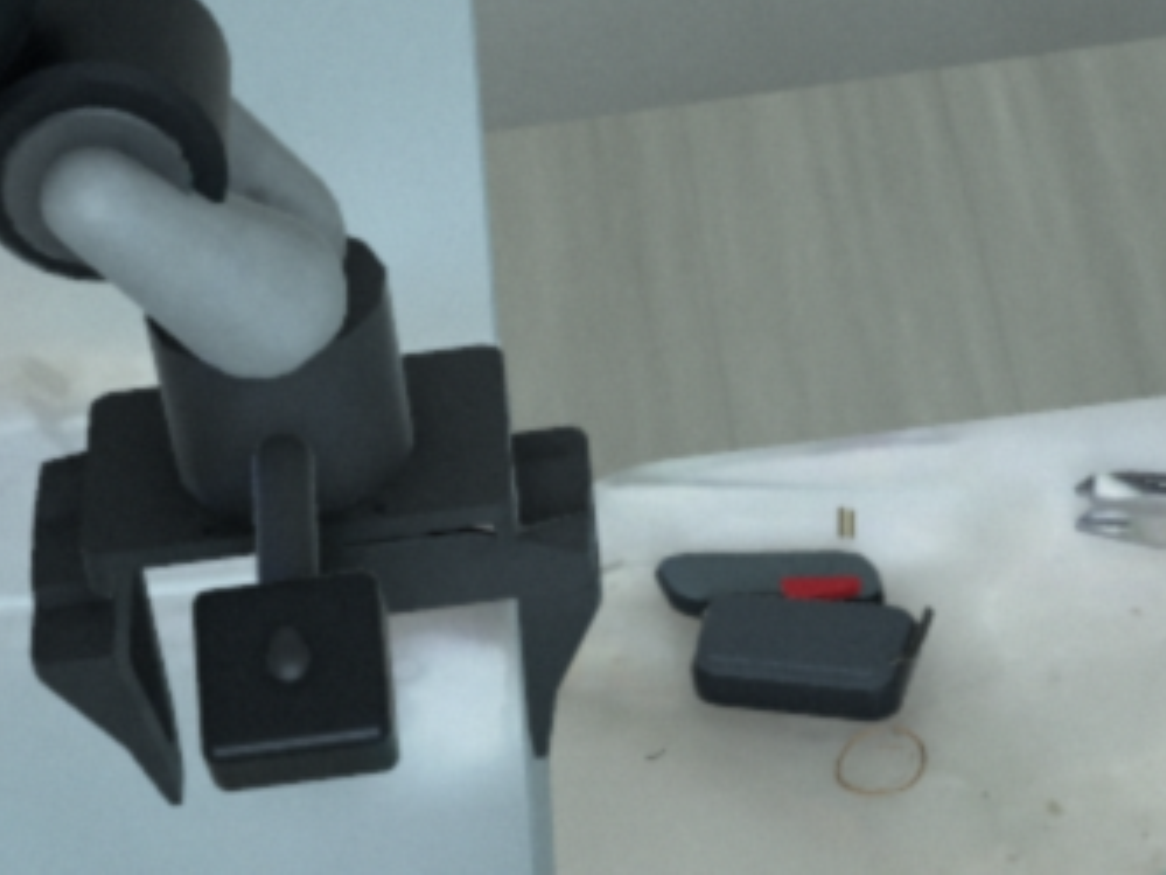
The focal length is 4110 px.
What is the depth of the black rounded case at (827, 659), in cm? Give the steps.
True span ≈ 6.7 cm
Edges: (693, 650), (916, 665)
Apparent span = √((916 − 693)² + (665 − 650)²) = 224 px
Distance from the camera = focal length × true span ÷ apparent span = 4110 × 6.7 ÷ 224 = 122.9 cm
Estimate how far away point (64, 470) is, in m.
1.01
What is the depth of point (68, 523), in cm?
100.5
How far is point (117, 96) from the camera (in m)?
0.89
